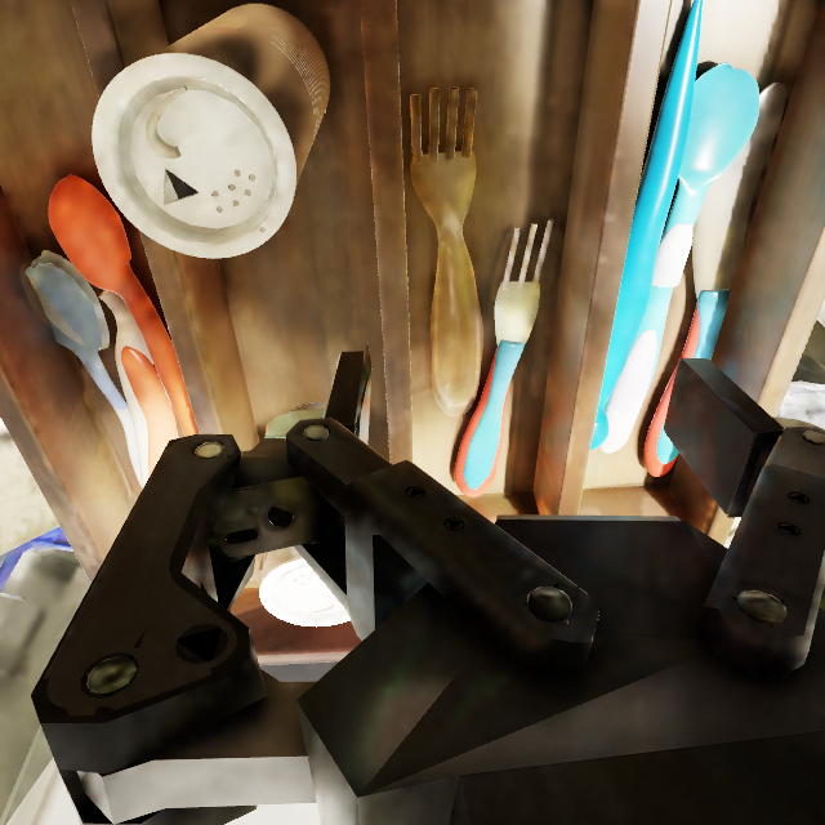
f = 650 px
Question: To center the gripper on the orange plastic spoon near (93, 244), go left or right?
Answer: The answer is left.

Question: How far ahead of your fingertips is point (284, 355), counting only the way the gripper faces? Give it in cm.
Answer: Point (284, 355) is 9.4 cm ahead.

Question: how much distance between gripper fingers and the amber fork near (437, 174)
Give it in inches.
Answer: Roughly 3.5 in.

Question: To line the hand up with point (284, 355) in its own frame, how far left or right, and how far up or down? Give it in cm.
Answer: You'd move 8.1 cm left and 3.6 cm down.

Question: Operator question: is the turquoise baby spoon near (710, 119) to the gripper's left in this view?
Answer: No

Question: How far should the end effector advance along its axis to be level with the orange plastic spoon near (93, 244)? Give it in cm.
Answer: 7.1 cm in the pointing direction.

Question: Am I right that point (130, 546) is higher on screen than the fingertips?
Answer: No.

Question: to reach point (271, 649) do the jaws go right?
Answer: No

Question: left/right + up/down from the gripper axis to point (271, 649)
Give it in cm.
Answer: It's 10.1 cm left and 19.8 cm down.

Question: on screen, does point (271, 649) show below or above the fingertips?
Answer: Point (271, 649) appears below the fingertips in the shot.

